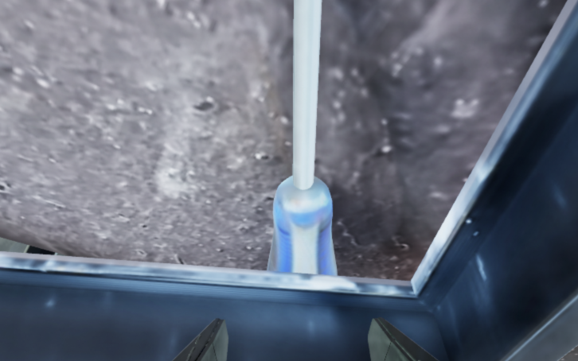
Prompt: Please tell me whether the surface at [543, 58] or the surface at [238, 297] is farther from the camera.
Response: the surface at [238, 297]

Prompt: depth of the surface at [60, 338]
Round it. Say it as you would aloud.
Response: thirteen centimetres

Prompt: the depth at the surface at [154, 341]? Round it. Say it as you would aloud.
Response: thirteen centimetres

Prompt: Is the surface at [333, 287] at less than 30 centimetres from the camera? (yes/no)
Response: yes

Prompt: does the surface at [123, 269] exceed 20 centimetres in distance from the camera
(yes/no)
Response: no

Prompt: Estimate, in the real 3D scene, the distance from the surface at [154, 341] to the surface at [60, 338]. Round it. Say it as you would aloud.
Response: three centimetres

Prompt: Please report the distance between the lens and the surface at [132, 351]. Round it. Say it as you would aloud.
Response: thirteen centimetres

